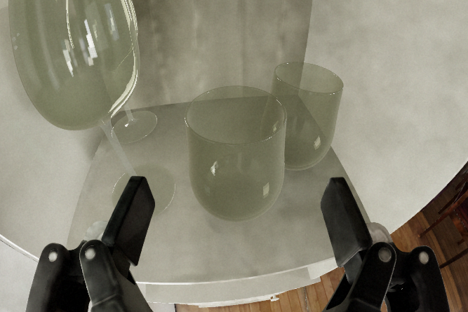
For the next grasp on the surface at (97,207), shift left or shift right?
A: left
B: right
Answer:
A
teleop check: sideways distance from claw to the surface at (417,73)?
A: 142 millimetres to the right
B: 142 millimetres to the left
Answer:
A
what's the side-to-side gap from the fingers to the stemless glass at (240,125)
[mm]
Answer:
2 millimetres to the right
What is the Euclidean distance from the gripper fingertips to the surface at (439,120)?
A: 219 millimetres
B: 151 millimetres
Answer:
B
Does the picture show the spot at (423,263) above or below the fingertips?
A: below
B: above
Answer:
A
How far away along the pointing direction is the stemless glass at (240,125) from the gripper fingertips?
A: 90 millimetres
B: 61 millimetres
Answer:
A
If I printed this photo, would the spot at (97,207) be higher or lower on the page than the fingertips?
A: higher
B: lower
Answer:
B
